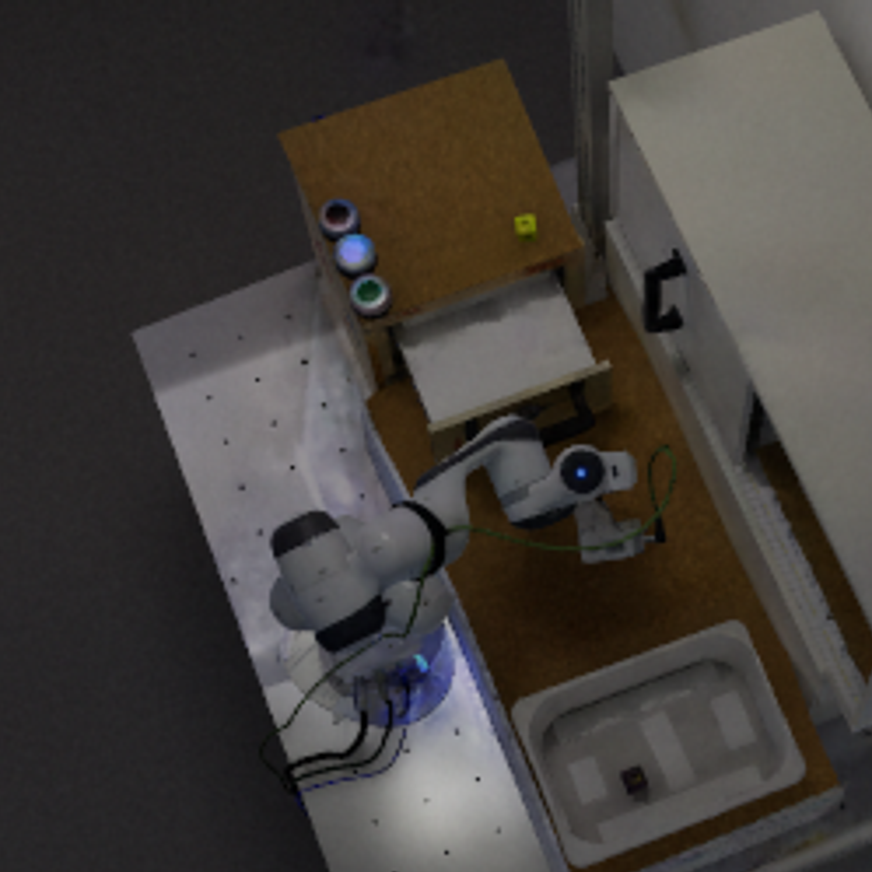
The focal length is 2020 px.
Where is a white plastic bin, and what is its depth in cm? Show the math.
Position in the image: (642, 705)
Edges: (542, 787), (773, 695)
Span in the image = sqrt((773 - 542)^2 + (787 - 695)^2) = 249 px
Physical span ≈ 41.3 cm
Depth = focal length * physical span / span in the image = 2020 * 41.3 / 249 = 335.0 cm
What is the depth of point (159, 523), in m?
4.55
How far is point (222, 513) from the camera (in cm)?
370.6
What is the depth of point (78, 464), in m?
4.59
